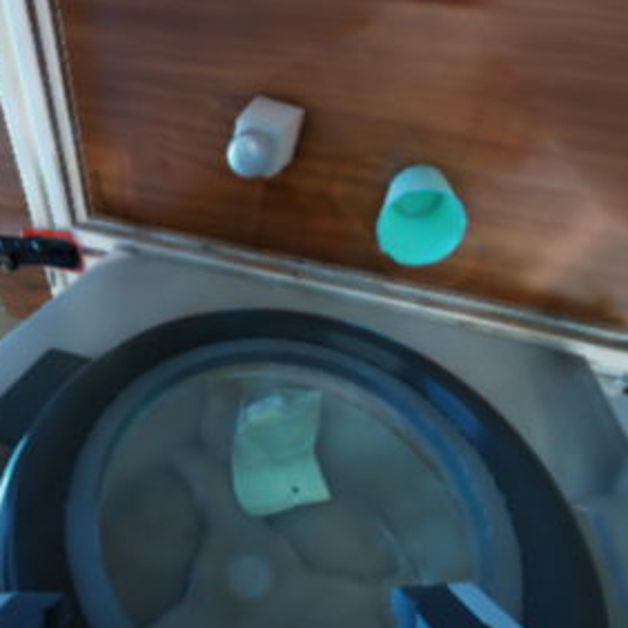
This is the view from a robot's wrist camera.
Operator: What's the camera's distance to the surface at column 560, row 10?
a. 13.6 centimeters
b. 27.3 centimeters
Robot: b
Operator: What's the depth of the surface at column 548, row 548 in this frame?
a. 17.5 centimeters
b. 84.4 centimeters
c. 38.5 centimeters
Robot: a
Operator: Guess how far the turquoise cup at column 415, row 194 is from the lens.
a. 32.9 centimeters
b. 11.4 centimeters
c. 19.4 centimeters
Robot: a
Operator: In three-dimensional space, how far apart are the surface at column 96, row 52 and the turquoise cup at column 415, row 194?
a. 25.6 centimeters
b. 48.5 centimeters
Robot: a
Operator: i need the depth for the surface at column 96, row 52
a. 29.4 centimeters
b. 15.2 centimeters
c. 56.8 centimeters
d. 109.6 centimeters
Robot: a
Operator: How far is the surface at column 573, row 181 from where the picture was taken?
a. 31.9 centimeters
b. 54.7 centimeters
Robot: a
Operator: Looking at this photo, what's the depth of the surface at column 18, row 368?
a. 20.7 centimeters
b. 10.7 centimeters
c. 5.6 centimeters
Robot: a
